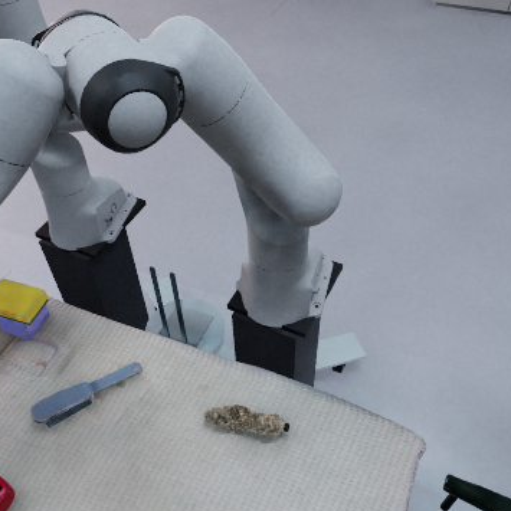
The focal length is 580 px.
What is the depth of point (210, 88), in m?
0.707
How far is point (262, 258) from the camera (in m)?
1.020
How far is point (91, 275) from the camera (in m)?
1.324
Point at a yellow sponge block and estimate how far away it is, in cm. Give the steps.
Pixel: (25, 307)
Opposite edges: (9, 319), (20, 283)
Size in pixels = √((20 − 9)² + (319 − 283)²) = 38 px
True size ≈ 7.6 cm
Distance = focal length × true size / size in pixels = 580 × 7.6 / 38 = 116.0 cm
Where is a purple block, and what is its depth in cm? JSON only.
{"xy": [10, 324], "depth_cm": 112.4}
